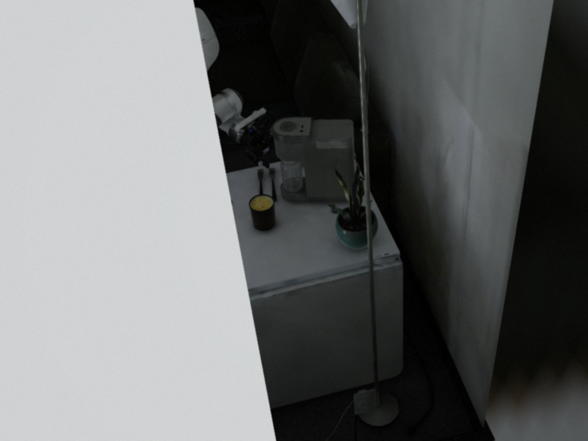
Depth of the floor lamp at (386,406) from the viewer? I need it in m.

2.92 m

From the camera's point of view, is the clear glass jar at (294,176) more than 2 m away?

yes

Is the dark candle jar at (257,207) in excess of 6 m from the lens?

no

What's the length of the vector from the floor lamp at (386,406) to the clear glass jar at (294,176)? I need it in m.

0.94 m

